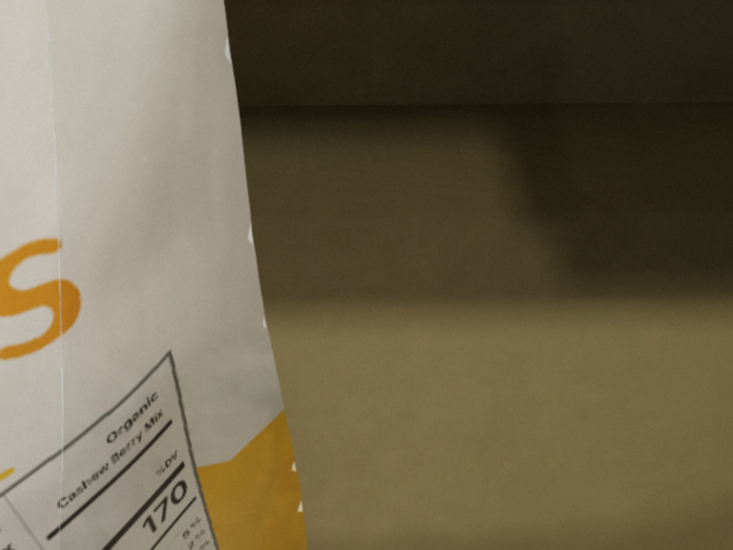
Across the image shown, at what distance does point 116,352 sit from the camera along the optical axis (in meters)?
0.09

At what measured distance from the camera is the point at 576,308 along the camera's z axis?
1.121 feet

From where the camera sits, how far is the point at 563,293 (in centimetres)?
34.8

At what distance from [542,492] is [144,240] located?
231 millimetres

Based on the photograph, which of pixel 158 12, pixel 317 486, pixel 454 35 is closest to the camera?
pixel 158 12

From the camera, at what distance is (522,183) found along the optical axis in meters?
0.40

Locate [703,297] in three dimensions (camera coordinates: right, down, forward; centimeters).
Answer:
(14.7, 1.0, 34.7)

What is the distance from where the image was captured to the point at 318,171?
1.323 feet

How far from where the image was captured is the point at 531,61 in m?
0.43

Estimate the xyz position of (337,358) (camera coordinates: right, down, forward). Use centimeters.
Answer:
(-1.2, 3.4, 32.2)

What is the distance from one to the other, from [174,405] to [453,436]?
0.21m

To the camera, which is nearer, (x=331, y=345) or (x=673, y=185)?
(x=331, y=345)

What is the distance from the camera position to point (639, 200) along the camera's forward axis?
391mm

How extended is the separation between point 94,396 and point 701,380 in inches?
11.16

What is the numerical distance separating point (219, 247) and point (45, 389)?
26 millimetres

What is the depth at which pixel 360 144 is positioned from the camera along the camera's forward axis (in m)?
0.42

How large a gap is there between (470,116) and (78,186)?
1.251 ft

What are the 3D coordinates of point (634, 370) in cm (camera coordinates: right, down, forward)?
(10.7, 3.9, 31.9)

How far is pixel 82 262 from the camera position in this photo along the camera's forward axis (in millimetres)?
78

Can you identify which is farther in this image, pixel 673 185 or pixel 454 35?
pixel 454 35

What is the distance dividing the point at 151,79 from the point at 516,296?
0.936 feet

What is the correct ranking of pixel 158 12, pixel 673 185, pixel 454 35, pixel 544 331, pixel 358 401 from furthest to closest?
pixel 454 35, pixel 673 185, pixel 544 331, pixel 358 401, pixel 158 12

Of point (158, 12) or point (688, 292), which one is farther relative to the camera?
point (688, 292)
